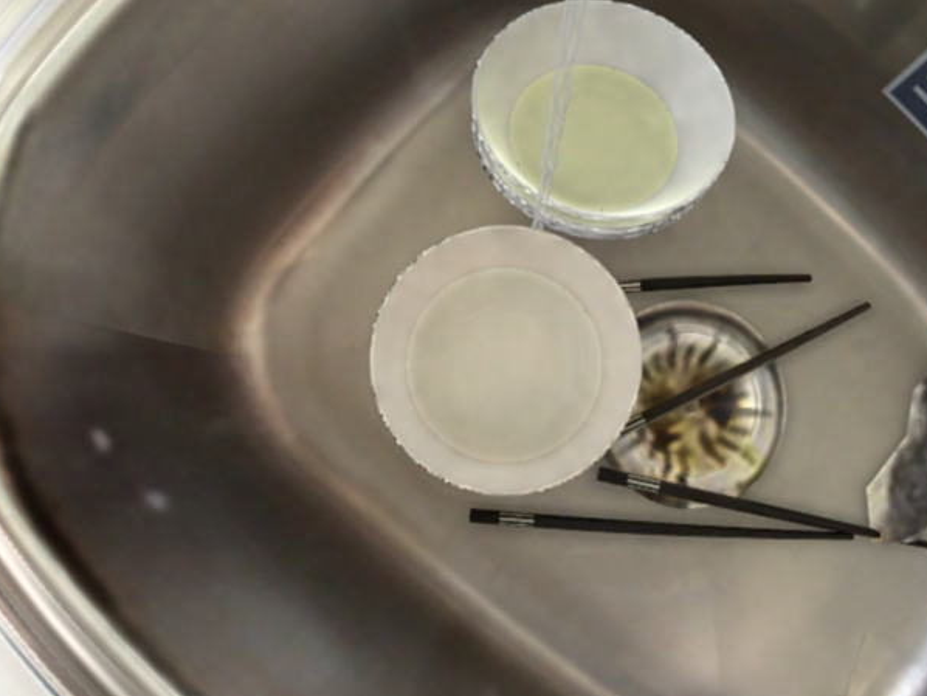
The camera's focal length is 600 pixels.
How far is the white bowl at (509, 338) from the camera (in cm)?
27.6
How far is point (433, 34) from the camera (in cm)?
27.2
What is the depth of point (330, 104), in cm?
25.4
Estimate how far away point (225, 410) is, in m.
0.279
